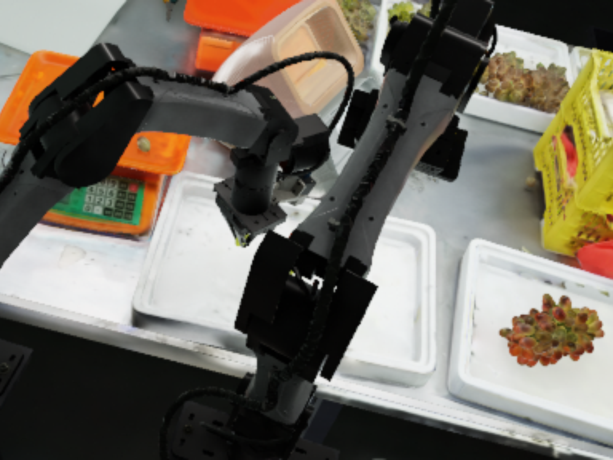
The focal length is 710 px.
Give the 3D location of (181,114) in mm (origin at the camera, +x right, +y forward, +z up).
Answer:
(-135, 762, 125)

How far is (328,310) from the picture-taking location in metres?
0.50

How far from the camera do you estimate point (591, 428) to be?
42.81 inches

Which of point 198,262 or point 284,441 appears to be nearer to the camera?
point 284,441

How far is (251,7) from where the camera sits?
145.0 cm

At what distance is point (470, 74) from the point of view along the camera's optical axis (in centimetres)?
57.4

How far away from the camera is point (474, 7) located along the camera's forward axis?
0.66m

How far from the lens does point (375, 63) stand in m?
1.53

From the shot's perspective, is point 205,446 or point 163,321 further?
point 163,321

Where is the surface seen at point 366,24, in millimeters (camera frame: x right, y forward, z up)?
(141, 1682, 485)

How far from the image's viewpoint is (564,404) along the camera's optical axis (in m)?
1.13

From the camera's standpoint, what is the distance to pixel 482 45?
0.59 m

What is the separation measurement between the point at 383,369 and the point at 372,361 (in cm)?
2.6

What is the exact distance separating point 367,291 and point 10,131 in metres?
0.81

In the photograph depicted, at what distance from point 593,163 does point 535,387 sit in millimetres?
404

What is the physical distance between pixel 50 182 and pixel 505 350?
78.0cm

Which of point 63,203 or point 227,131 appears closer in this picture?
point 227,131
